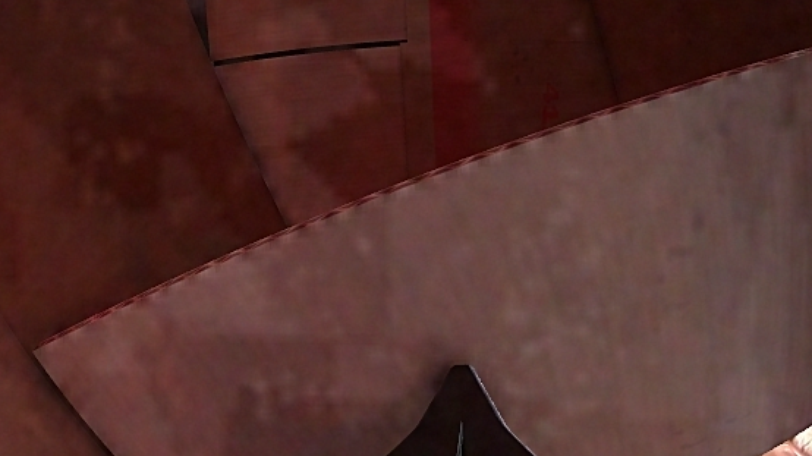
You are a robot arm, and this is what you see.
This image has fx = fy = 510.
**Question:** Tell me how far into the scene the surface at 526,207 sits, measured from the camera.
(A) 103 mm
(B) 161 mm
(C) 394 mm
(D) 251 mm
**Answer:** (A)

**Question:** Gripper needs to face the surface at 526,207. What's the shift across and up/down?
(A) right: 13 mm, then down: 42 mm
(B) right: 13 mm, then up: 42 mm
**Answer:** (B)

